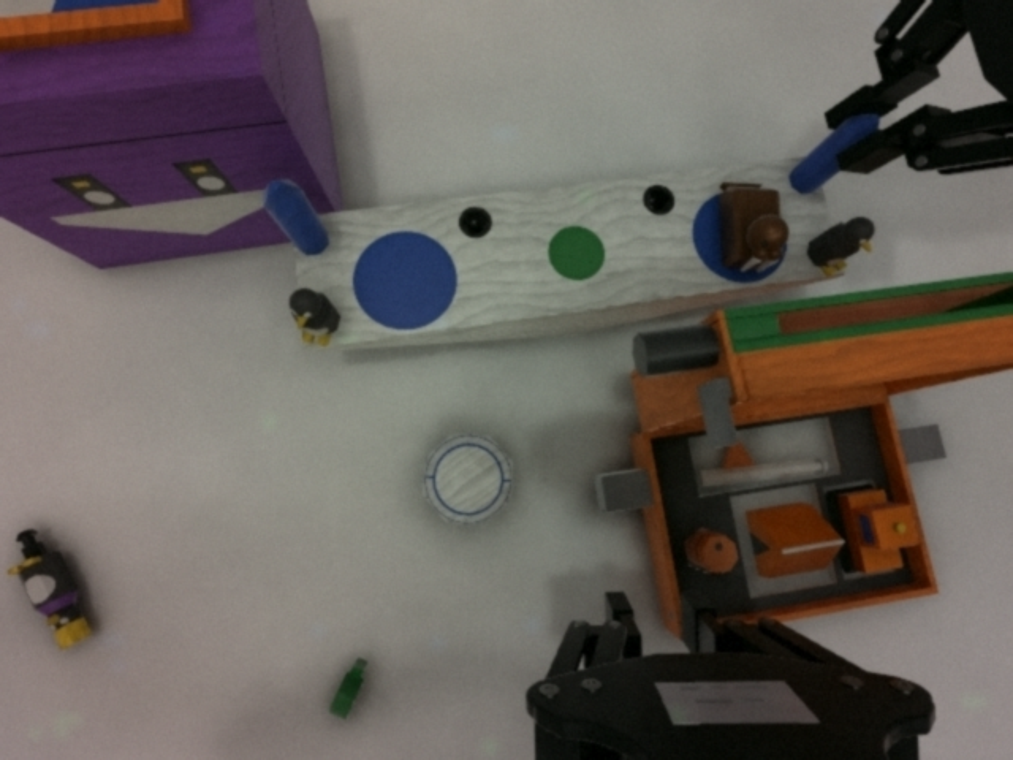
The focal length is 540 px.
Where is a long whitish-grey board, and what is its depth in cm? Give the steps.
Position in the image: (510, 282)
Endpoints: (296, 271), (829, 212)
Size in the image = sqrt((829 - 296)^2 + (271 - 212)^2) = 536 px
True size: about 22.9 cm
Distance from the camera = focal length * true size / size in the image = 540 * 22.9 / 536 = 23.1 cm
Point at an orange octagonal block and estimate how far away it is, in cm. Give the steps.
Position in the image: (711, 553)
Endpoints: (687, 538), (735, 562)
Size in the image = sqrt((735 - 687)^2 + (562 - 538)^2) = 54 px
True size: about 2.2 cm
Distance from the camera = focal length * true size / size in the image = 540 * 2.2 / 54 = 22.0 cm
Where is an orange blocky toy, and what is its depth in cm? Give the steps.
Position in the image: (850, 509)
Endpoints: (864, 484), (883, 569)
Size in the image = sqrt((883 - 864)^2 + (569 - 484)^2) = 87 px
True size: about 3.8 cm
Distance from the camera = focal length * true size / size in the image = 540 * 3.8 / 87 = 23.6 cm
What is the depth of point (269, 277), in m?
0.259
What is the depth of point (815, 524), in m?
0.234
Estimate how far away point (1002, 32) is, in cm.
15.7
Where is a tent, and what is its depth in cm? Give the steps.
Position in the image: (792, 542)
Endpoints: (791, 503), (802, 572)
Size in the image = sqrt((802 - 791)^2 + (572 - 503)^2) = 70 px
True size: about 3.0 cm
Distance from the camera = focal length * true size / size in the image = 540 * 3.0 / 70 = 23.1 cm
